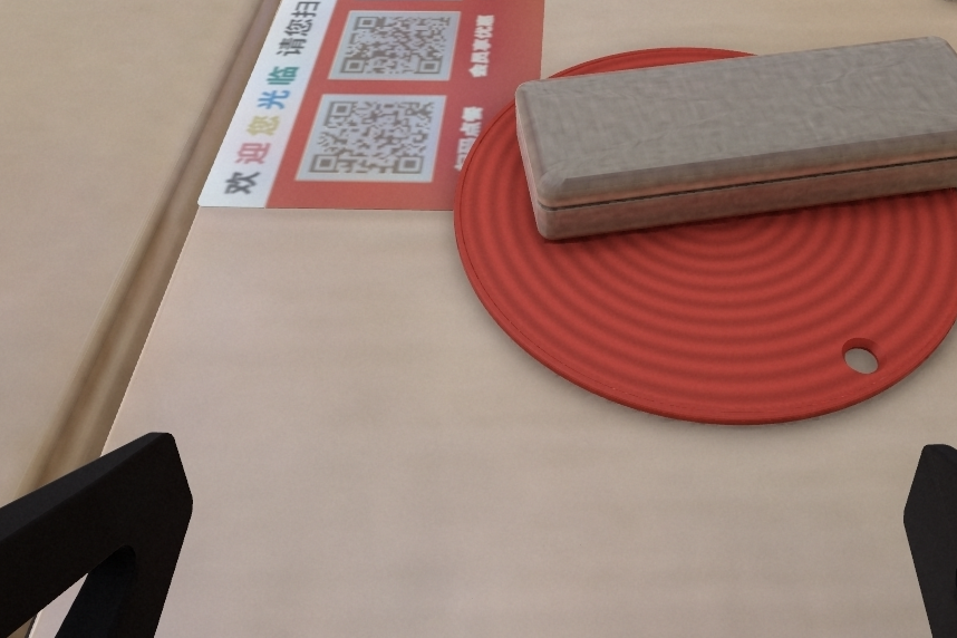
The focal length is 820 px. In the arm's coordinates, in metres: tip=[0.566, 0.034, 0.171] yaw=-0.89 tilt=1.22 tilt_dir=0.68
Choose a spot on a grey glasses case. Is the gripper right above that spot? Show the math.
Grey glasses case: at (771, 122)
Spot straight below the gripper: below the picture
Error right in the picture ≈ 0.070 m
Error up in the picture ≈ 0.167 m
Picture right, in the arm's axes = (cos(yaw), sin(yaw)) = (cos(-0.89), sin(-0.89)) = (0.629, -0.777)
Picture up, in the arm's axes = (-sin(yaw), cos(yaw)) = (0.777, 0.629)
Move = error right × picture right + error up × picture up = 0.070 × (0.629, -0.777) + 0.167 × (0.777, 0.629) = (0.174, 0.051) m
Goal = tip + move = (0.566, 0.034) + (0.174, 0.051) = (0.740, 0.085) m
Length of the move = √(0.174² + 0.051²) = 0.181 m
Lined up (within 0.02 m)? 0.181 ≥ 0.02, so no
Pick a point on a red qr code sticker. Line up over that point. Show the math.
Red qr code sticker: at (445, 25)
Spot straight below the gripper: below the picture
Error right in the picture ≈ -0.054 m
Error up in the picture ≈ 0.267 m
Picture right, in the arm's axes = (cos(yaw), sin(yaw)) = (cos(-0.89), sin(-0.89)) = (0.629, -0.777)
Picture up, in the arm's axes = (-sin(yaw), cos(yaw)) = (0.777, 0.629)
Move = error right × picture right + error up × picture up = -0.054 × (0.629, -0.777) + 0.267 × (0.777, 0.629) = (0.173, 0.210) m
Goal = tip + move = (0.566, 0.034) + (0.173, 0.210) = (0.739, 0.244) m
Length of the move = √(0.173² + 0.210²) = 0.272 m
Already lined up (within 0.02 m)? 0.272 ≥ 0.02, so no
